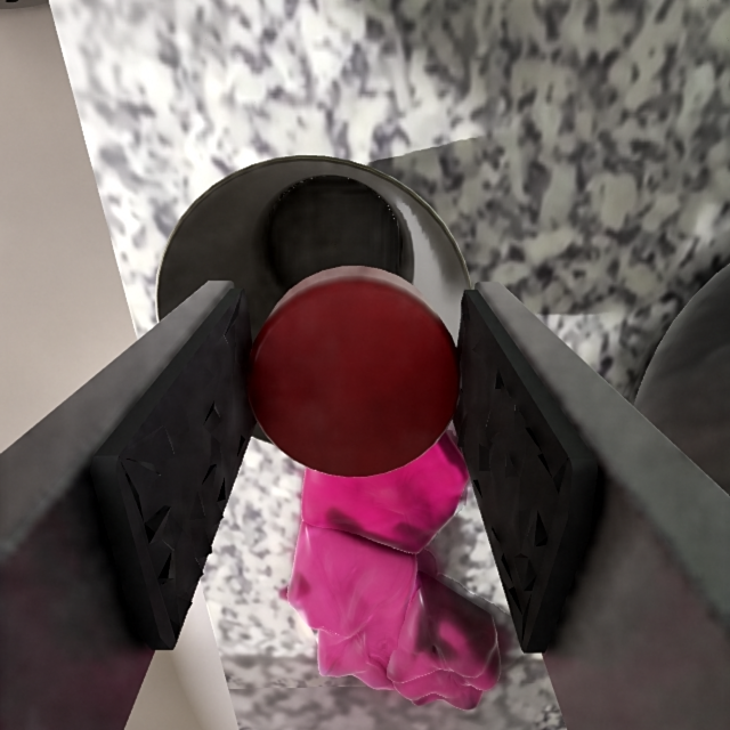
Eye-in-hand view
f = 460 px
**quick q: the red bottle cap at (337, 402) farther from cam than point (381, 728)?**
no

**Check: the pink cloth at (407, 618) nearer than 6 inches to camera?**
no

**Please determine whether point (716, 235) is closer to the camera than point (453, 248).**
no

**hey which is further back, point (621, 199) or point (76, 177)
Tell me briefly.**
Looks like point (76, 177).

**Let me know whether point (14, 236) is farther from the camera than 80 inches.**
no

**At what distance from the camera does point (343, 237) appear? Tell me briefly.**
Depth: 8.0 inches.

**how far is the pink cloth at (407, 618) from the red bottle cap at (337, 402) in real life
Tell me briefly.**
roughly 11.3 inches

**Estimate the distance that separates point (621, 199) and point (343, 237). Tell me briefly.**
~4.7 inches

